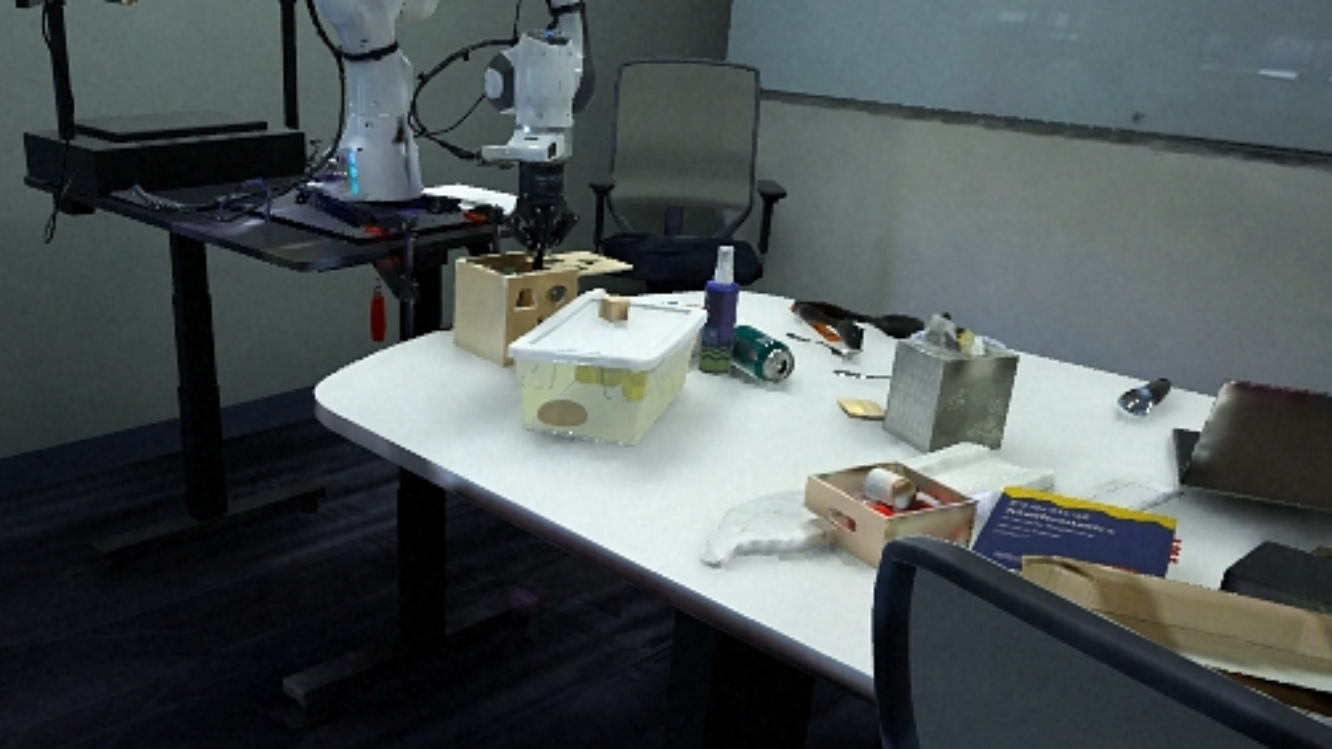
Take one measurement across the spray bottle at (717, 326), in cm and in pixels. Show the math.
Real size ≈ 14.3 cm
Edges: (713, 375), (722, 283)
Size in the image = sqrt((722 - 713)^2 + (375 - 283)^2) = 92 px
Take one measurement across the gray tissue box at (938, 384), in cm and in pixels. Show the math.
Real size ≈ 15.4 cm
Edges: (892, 375), (1011, 398)
Size in the image = sqrt((1011 - 892)^2 + (398 - 375)^2) = 121 px
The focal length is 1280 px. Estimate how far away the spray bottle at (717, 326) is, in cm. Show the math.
Distance = focal length * real size / size in the image = 1280 * 14.3 / 92 = 199.0 cm
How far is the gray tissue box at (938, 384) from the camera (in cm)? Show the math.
Distance = focal length * real size / size in the image = 1280 * 15.4 / 121 = 162.9 cm
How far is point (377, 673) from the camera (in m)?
2.476
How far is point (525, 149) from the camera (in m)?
1.898
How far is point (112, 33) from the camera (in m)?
3.161
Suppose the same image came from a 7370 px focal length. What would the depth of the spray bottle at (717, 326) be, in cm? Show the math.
Distance = focal length * real size / size in the image = 7370 * 14.3 / 92 = 1145.6 cm
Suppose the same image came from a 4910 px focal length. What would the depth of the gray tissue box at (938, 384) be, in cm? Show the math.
Distance = focal length * real size / size in the image = 4910 * 15.4 / 121 = 624.9 cm
